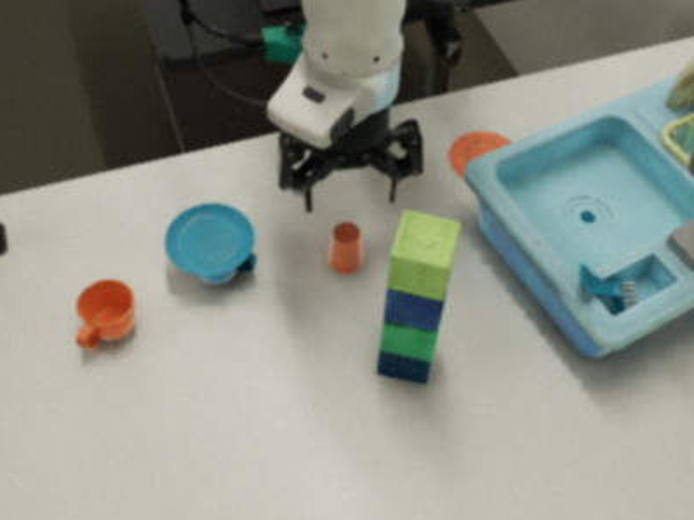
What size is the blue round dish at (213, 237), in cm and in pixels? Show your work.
True span ~ 9.7 cm
Edges: (165, 240), (253, 240)
Span in the image = 253 - 165 = 88 px
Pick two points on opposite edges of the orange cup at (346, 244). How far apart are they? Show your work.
True span ~ 6.3 cm
Edges: (346, 222), (346, 274)
Span in the image = 274 - 222 = 52 px
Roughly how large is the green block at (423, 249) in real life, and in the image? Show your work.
True span ~ 7.3 cm
Edges: (413, 293), (431, 215)
Span in the image = sqrt((431 - 413)**2 + (293 - 215)**2) = 80 px
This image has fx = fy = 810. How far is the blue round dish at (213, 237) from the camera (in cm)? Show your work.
Depth = focal length * true span / span in the image = 810 * 9.7 / 88 = 89.3 cm
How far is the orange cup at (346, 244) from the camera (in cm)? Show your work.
Depth = focal length * true span / span in the image = 810 * 6.3 / 52 = 98.1 cm
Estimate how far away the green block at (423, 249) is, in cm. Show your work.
Depth = focal length * true span / span in the image = 810 * 7.3 / 80 = 73.9 cm
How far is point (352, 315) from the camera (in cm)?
90.8
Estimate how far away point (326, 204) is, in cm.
100.6
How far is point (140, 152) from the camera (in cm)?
191.2
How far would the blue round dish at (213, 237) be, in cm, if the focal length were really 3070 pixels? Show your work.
Depth = focal length * true span / span in the image = 3070 * 9.7 / 88 = 338.4 cm
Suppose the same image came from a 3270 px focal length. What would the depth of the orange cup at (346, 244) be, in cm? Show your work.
Depth = focal length * true span / span in the image = 3270 * 6.3 / 52 = 396.2 cm
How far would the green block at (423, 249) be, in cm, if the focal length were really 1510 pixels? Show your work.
Depth = focal length * true span / span in the image = 1510 * 7.3 / 80 = 137.8 cm
